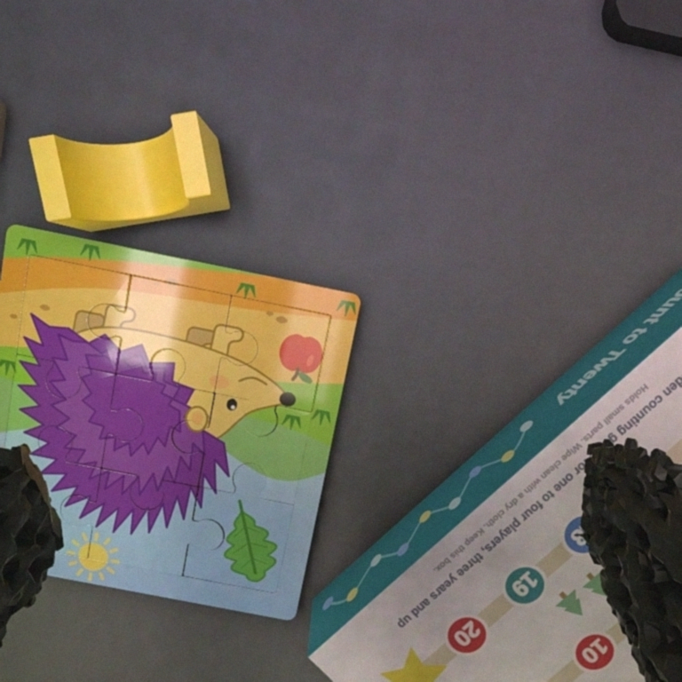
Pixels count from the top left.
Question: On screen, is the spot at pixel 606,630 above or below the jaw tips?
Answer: Below

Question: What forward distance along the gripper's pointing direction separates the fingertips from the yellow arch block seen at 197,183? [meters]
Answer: 0.109 meters

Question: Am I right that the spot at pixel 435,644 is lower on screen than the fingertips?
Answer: Yes

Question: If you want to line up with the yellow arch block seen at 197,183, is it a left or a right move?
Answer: Left

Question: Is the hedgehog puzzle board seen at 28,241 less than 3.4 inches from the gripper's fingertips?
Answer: No

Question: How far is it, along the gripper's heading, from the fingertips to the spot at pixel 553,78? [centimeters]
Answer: 14.5 centimeters

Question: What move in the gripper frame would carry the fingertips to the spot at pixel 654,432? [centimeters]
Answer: Right by 11.3 centimeters; down by 3.6 centimeters; forward by 8.9 centimeters

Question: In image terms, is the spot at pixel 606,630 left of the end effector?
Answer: No

